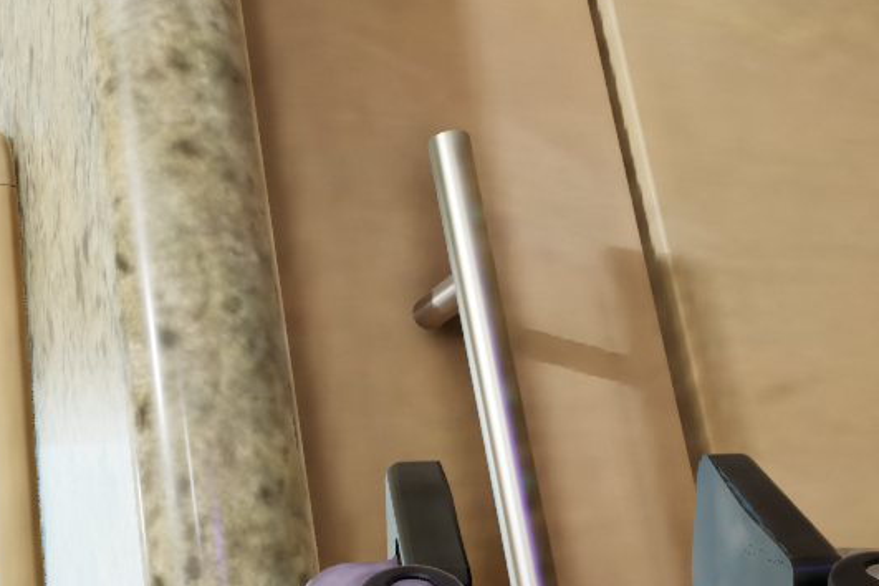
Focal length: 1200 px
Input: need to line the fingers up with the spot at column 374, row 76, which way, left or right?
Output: Left.
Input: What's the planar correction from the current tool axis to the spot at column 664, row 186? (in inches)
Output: Right: 2.6 inches; up: 0.8 inches.
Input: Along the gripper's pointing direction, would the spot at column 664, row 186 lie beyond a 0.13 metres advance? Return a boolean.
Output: True
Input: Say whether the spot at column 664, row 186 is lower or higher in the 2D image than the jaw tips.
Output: Higher.
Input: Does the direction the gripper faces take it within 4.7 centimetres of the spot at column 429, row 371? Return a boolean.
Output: True
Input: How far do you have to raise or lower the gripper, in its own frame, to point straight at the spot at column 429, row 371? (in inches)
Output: Down: 0.8 inches.
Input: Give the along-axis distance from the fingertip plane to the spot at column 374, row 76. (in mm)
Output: Roughly 178 millimetres.
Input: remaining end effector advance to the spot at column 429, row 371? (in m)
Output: Roughly 0.134 metres.
